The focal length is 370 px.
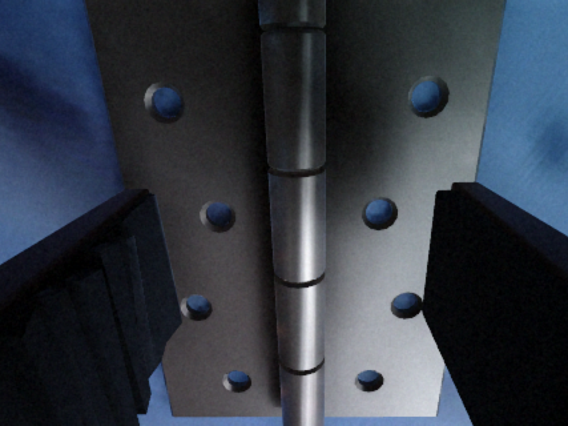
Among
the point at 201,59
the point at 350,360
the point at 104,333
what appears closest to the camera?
the point at 104,333

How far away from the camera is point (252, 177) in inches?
3.11

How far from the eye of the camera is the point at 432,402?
0.330 feet

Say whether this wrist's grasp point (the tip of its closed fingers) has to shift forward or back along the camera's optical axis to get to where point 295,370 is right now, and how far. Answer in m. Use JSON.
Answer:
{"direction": "forward", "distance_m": 0.021}

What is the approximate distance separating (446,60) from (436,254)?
0.037 meters

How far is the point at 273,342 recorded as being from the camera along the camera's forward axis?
96mm

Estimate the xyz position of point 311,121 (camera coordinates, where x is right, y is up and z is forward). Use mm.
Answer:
(5, 16, 66)

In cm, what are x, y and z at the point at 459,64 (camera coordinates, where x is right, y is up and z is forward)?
(3.3, 2.8, 6.8)

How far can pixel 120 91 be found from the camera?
0.242ft

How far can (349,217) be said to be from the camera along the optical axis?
81 millimetres

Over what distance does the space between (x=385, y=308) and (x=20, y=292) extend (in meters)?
0.075

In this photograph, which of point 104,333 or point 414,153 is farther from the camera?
point 414,153

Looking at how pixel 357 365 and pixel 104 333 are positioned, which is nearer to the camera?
pixel 104 333

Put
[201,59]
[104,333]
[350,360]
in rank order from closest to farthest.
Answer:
[104,333], [201,59], [350,360]

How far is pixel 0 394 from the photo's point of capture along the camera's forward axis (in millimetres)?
32

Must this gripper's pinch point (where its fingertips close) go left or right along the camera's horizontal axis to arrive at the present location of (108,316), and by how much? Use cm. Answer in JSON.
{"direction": "left", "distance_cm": 2.4}

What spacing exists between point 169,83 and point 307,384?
7.4cm

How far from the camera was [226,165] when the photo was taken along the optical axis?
78 mm

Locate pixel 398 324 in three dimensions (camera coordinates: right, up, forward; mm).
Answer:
(29, -28, 91)

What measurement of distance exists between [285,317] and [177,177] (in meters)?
0.039

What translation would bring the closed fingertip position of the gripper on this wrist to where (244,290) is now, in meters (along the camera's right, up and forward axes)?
(-0.013, -0.011, 0.023)

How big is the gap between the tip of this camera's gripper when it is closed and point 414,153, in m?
0.032

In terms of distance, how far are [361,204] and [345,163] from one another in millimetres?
10

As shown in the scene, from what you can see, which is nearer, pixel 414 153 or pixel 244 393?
pixel 414 153

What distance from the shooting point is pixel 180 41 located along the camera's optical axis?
0.229ft

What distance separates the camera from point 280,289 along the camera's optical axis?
0.265ft
